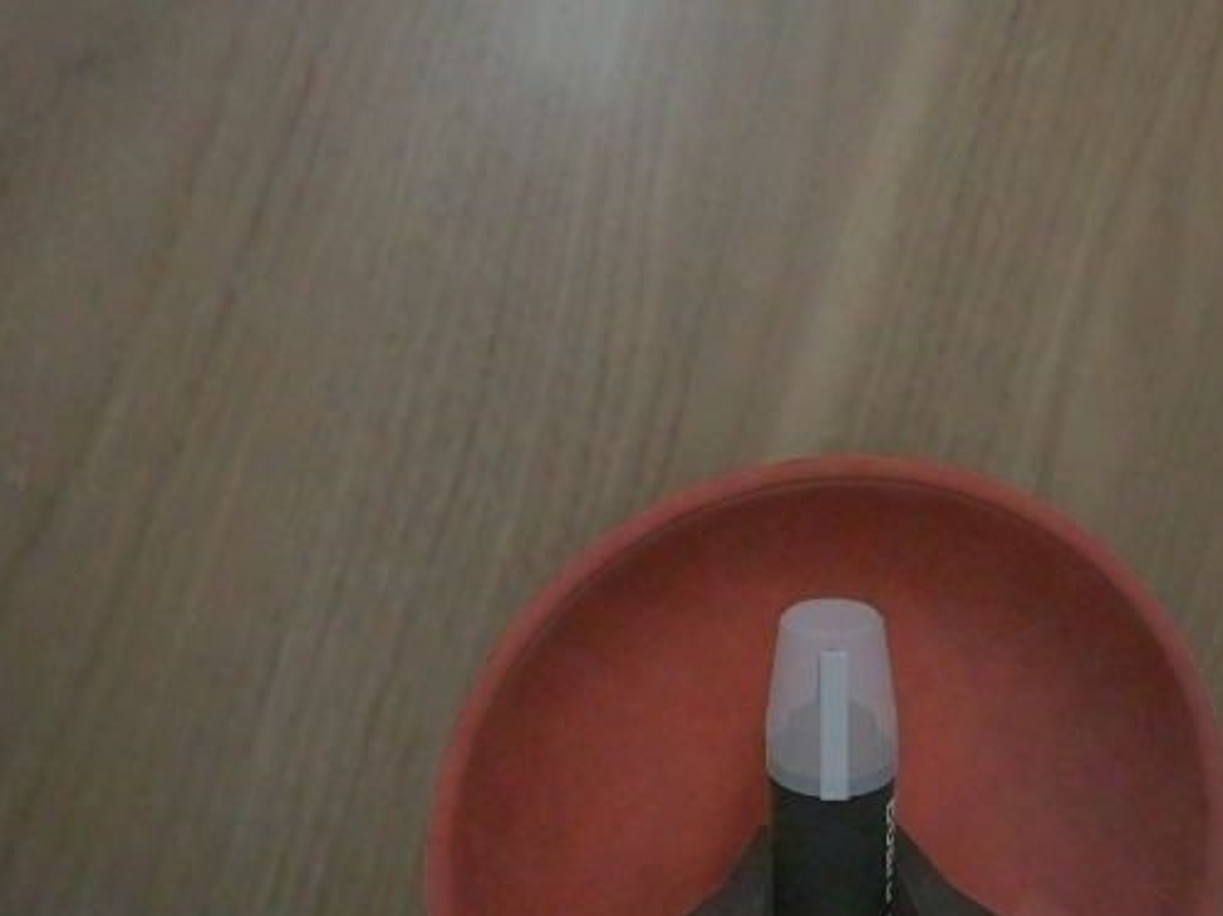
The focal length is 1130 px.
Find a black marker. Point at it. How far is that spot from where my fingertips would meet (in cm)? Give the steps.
Where the fingertips would meet: pixel (833, 863), depth ≈ 18.3 cm
Black marker: pixel (843, 870), depth ≈ 16.3 cm
Ahead = object depth - fingertip depth = 16.3 - 18.3 = -2.0 cm
Right of the fingertips ≈ 0.0 cm
Down from the fingertips ≈ -0.8 cm
Total distance = sqrt(ahead^2 + right^2 + down^2) = sqrt((-2.0)^2 + 0.0^2 + (-0.8)^2) = 2.2 cm
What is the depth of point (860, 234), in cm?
27.0
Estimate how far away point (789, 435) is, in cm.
27.1
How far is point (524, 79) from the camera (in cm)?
25.8
